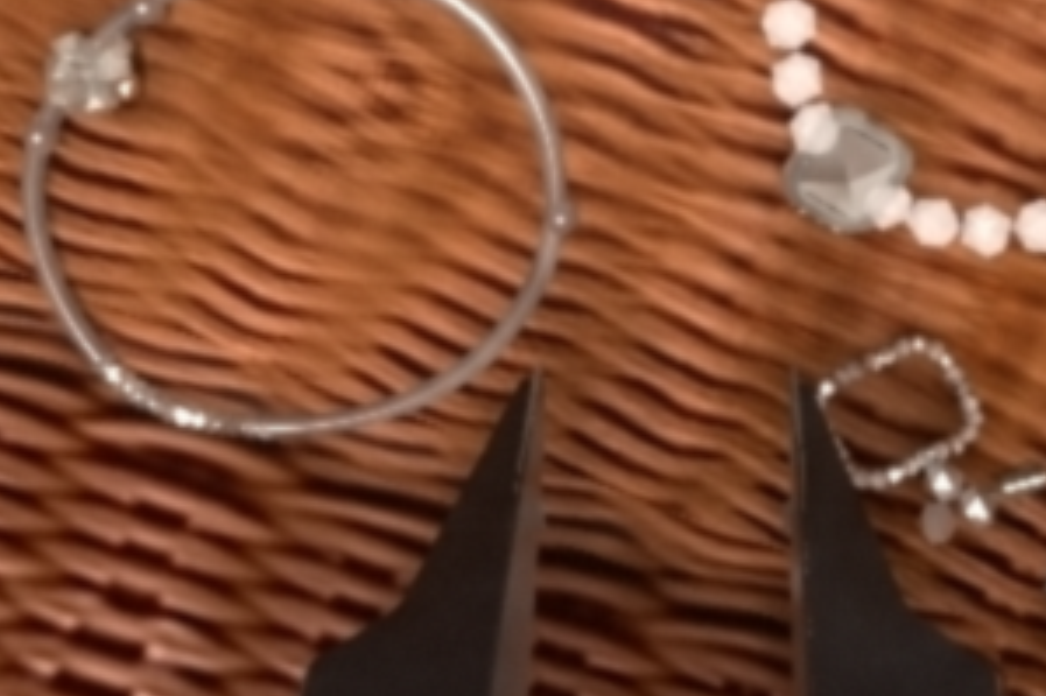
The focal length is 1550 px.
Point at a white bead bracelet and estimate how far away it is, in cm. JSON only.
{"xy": [851, 190], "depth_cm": 16.3}
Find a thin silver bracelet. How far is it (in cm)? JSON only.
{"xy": [61, 78], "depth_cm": 16.9}
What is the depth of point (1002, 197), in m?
0.178
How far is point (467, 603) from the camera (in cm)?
10.8
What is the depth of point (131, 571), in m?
0.168
